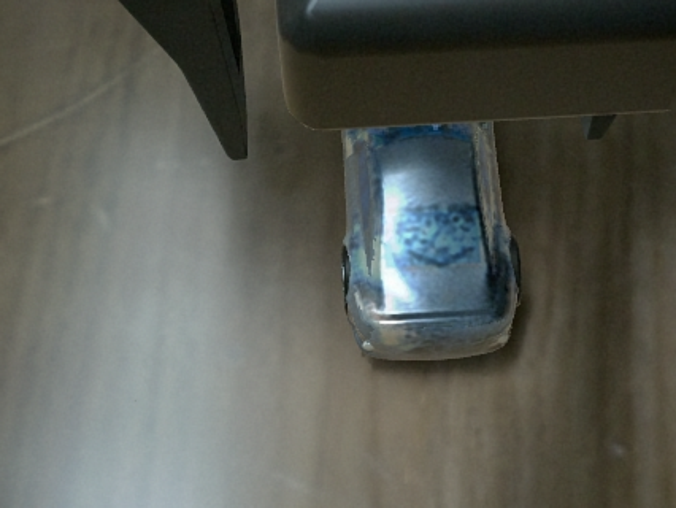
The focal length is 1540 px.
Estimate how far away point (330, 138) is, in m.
0.311
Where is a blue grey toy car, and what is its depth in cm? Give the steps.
Location: (421, 280)
Endpoints: (341, 247), (515, 237)
Apparent size = √((515 − 341)² + (247 − 237)²) = 174 px
Real size ≈ 3.2 cm
Distance from the camera = focal length × real size / apparent size = 1540 × 3.2 / 174 = 28.3 cm
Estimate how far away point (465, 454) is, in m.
0.282
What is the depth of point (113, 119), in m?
0.312
